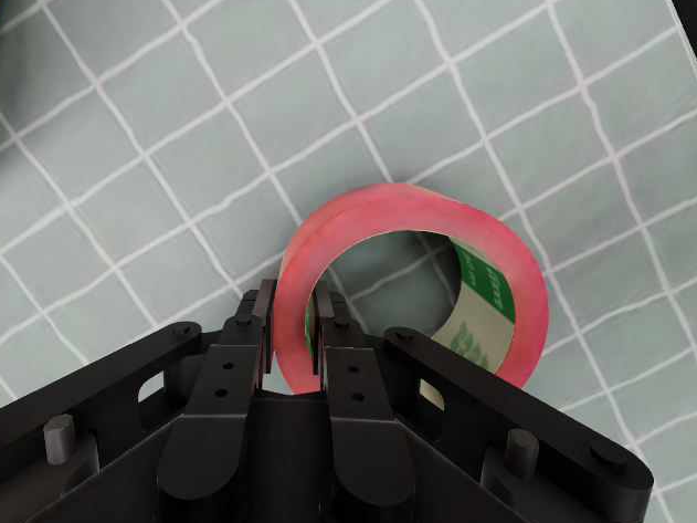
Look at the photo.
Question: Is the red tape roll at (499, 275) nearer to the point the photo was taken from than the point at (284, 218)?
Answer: yes

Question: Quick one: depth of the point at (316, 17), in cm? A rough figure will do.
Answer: I'd say 14 cm.

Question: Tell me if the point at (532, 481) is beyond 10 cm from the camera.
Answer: no

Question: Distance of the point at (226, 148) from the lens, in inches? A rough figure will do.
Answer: Roughly 6 in.

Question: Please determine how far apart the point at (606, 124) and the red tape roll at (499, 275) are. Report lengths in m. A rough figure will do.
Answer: I'd say 0.10 m.

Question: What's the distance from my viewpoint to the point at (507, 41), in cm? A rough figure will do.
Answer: It's roughly 16 cm from the lens.

